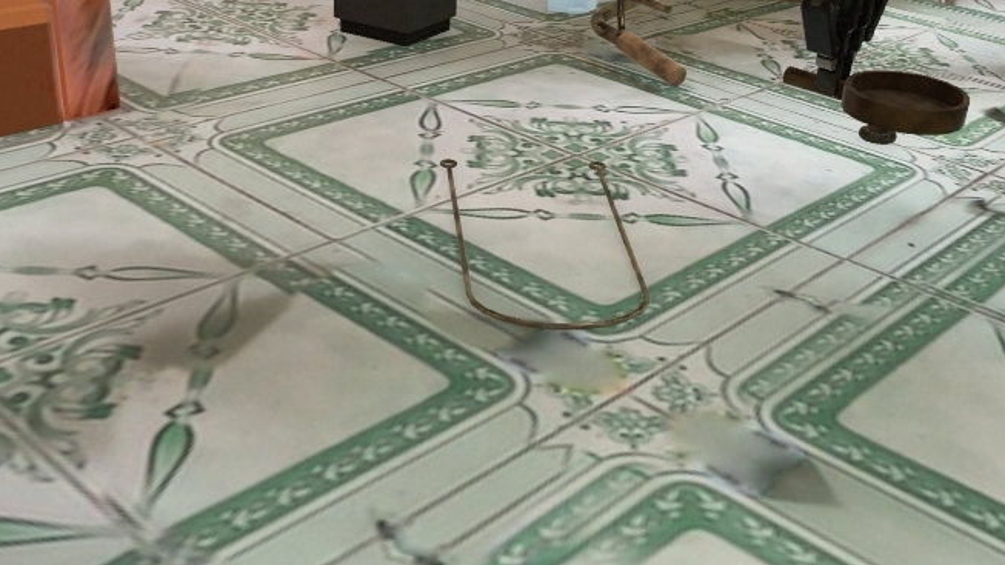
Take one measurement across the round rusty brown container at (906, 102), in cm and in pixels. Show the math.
Physical size ≈ 11.5 cm
Opposite edges: (839, 89), (966, 114)
Size in pixels = sqrt((966 - 839)^2 + (114 - 89)^2) = 129 px
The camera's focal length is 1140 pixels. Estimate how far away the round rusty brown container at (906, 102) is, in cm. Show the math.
Distance = focal length * physical size / size in pixels = 1140 * 11.5 / 129 = 101.6 cm
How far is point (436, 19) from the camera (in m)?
1.46
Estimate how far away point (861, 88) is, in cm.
107.0
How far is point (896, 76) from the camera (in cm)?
107.4
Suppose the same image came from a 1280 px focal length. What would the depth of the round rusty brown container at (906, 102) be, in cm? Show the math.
Distance = focal length * physical size / size in pixels = 1280 * 11.5 / 129 = 114.1 cm
